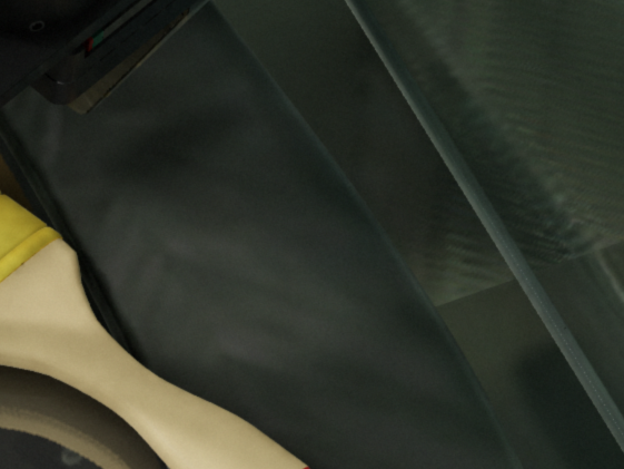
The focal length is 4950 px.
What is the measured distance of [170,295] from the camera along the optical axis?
1.290 m

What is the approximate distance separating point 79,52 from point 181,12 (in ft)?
0.144

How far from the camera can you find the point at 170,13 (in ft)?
3.969

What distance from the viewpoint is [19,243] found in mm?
1286

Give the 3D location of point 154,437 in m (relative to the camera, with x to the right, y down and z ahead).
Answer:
(-0.040, 0.051, 1.252)

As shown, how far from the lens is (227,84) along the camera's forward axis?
4.391ft

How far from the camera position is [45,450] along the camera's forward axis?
1.265m

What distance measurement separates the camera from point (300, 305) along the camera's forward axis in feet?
4.235

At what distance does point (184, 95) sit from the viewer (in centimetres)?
133.5

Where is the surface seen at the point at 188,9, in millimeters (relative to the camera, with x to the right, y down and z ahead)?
(-30, -55, 1223)

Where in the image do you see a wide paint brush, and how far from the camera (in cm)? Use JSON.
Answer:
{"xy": [25, 290], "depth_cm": 127.7}

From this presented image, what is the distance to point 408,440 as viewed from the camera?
1.265 metres

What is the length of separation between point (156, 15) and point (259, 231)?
0.118 metres
